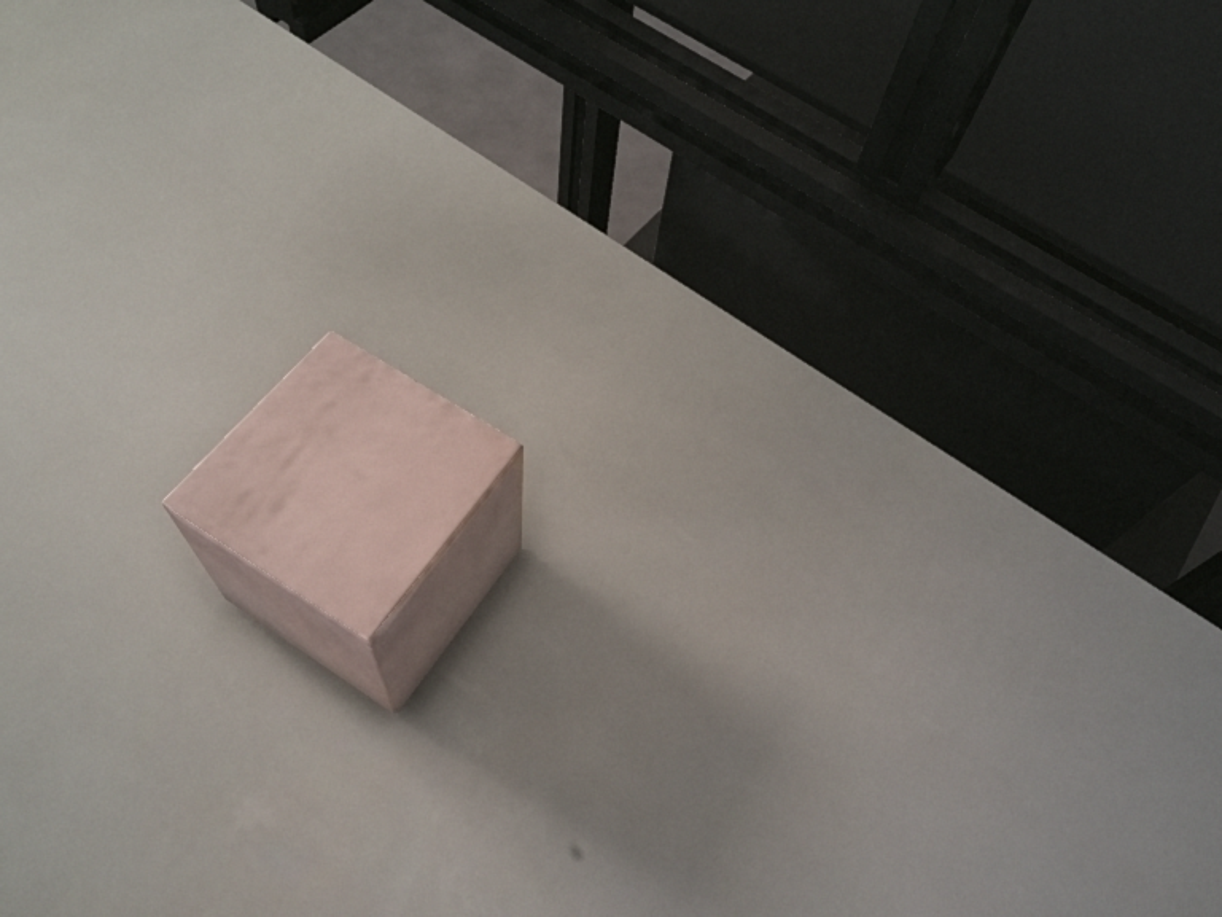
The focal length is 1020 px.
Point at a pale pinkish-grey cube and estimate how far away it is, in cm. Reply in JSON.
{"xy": [392, 508], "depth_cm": 23.5}
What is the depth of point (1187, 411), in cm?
38.6
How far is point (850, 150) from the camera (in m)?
0.431
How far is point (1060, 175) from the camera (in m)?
0.426
